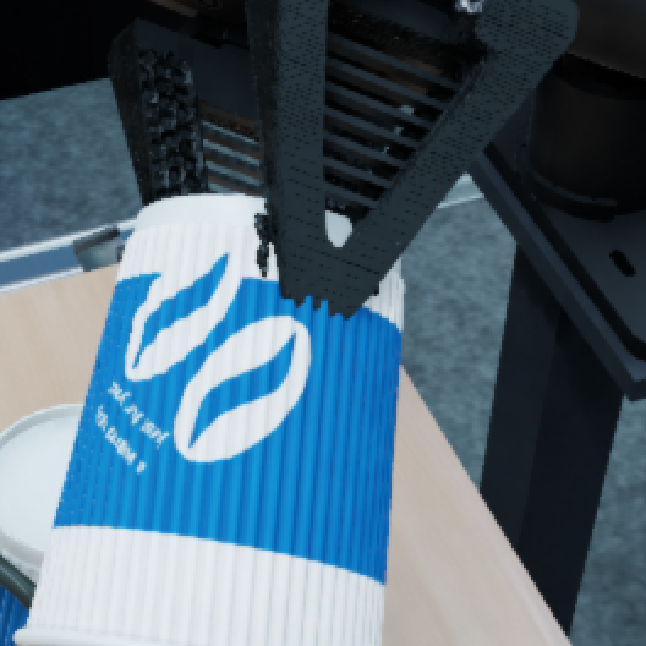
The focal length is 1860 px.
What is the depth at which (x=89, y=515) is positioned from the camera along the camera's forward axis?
0.35 m

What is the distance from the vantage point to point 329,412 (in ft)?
1.17

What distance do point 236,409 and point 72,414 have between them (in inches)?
7.89

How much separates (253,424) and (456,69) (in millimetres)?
86

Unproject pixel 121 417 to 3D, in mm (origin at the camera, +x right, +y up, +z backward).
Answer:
(-39, -18, -358)

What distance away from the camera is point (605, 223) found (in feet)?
2.49

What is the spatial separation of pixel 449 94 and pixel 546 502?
0.55 meters

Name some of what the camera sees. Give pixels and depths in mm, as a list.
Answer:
- paper cup [270,537]: 345 mm

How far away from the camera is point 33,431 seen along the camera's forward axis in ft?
1.77

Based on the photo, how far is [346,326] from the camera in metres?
0.36

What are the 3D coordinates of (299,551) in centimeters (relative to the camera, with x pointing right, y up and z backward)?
(-0.4, -4.3, -34.7)

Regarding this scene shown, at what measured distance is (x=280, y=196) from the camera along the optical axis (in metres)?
0.36

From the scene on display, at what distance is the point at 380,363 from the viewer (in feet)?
1.22

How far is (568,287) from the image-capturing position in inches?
29.46
